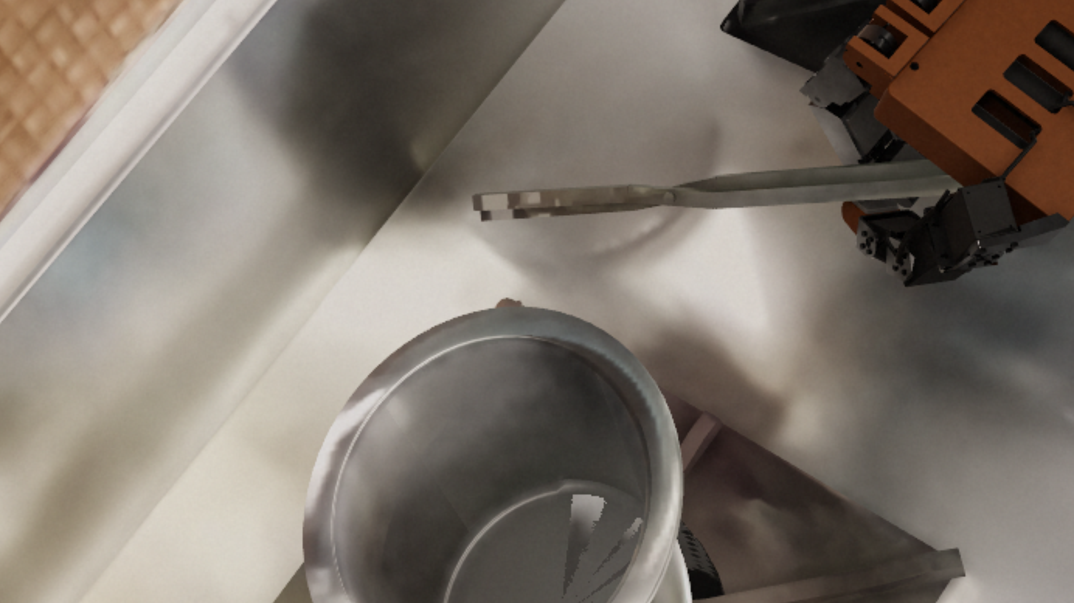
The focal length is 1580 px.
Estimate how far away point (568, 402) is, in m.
0.933
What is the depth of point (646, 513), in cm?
81.8
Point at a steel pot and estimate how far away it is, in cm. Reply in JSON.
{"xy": [539, 513], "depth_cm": 105.2}
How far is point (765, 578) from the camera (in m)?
1.021
